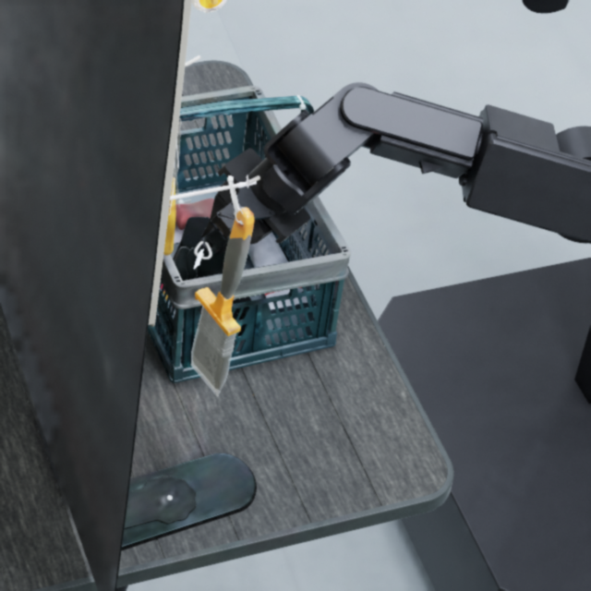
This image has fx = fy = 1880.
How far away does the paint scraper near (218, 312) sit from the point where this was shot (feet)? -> ~6.0 feet.
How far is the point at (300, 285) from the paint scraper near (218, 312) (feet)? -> ~0.8 feet.
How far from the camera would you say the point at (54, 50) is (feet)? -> ~5.4 feet.
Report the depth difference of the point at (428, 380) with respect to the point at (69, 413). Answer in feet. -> ~3.0 feet.
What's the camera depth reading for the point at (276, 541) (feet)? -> ~6.4 feet.
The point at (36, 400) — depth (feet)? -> ~6.6 feet.
